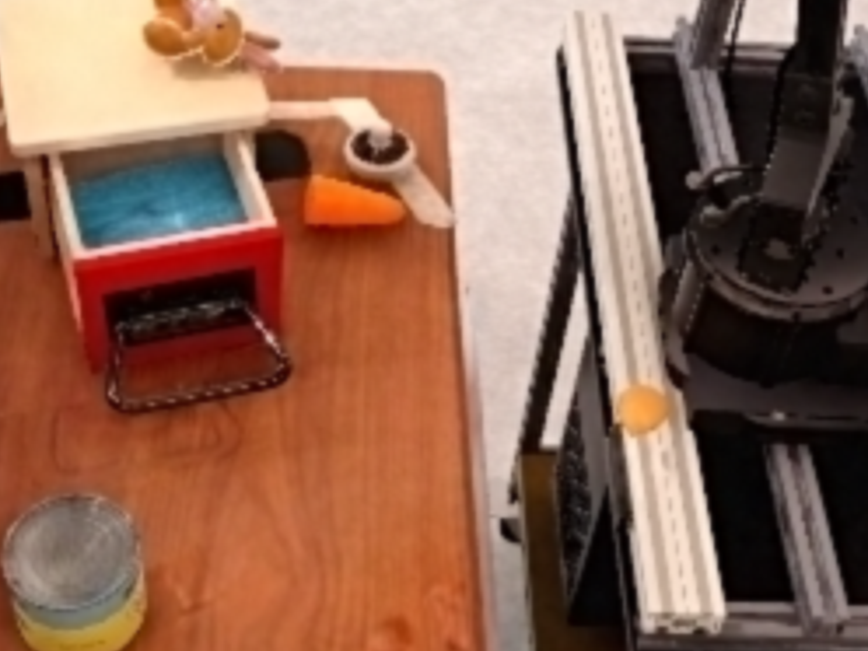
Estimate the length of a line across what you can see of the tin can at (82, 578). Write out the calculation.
Physical size ~ 6.1 cm
Edges: (11, 587), (143, 571)
Apparent size = sqrt((143 - 11)**2 + (587 - 571)**2) = 133 px
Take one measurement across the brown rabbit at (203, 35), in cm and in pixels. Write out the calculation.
Physical size ~ 7.8 cm
Edges: (154, 6), (268, 73)
Apparent size = sqrt((268 - 154)**2 + (73 - 6)**2) = 132 px
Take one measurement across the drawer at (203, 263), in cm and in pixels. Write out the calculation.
Physical size ~ 11.7 cm
Edges: (70, 289), (282, 249)
Apparent size = sqrt((282 - 70)**2 + (289 - 249)**2) = 216 px
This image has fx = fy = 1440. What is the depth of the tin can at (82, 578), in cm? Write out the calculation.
Depth = focal length * physical size / apparent size = 1440 * 6.1 / 133 = 66.0 cm
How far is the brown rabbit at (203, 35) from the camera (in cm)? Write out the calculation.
Depth = focal length * physical size / apparent size = 1440 * 7.8 / 132 = 85.1 cm
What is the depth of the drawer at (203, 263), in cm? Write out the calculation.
Depth = focal length * physical size / apparent size = 1440 * 11.7 / 216 = 78.0 cm
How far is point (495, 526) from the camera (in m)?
1.551
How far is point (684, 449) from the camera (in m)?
0.783
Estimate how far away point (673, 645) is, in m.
0.737
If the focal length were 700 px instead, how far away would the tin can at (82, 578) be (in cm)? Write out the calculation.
Depth = focal length * physical size / apparent size = 700 * 6.1 / 133 = 32.1 cm
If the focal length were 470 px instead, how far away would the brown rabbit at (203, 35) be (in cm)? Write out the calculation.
Depth = focal length * physical size / apparent size = 470 * 7.8 / 132 = 27.8 cm
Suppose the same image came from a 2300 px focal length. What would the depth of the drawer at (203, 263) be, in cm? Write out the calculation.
Depth = focal length * physical size / apparent size = 2300 * 11.7 / 216 = 124.6 cm
